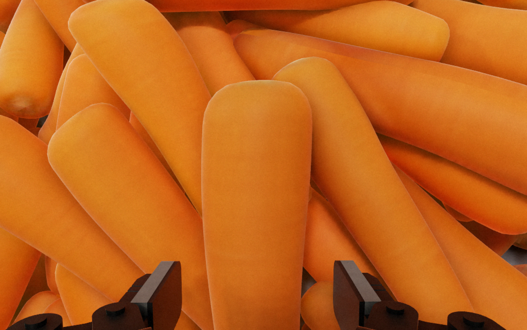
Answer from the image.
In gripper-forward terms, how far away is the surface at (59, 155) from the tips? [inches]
0.9 in along the approach axis.
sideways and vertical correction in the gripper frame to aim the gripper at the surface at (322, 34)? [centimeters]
The in-plane displacement from the gripper axis to the surface at (322, 34) amounts to 3.4 cm right and 11.0 cm up.
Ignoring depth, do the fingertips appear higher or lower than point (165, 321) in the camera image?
In the camera image, the fingertips appear higher than point (165, 321).
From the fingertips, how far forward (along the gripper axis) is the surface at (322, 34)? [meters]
About 0.067 m, forward only.
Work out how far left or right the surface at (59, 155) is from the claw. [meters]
0.086 m left to line up with the surface at (59, 155).
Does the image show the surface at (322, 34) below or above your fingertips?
In the image, the surface at (322, 34) is above the fingertips.
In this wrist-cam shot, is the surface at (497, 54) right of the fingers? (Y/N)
Y
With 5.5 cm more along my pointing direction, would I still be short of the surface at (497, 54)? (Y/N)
N
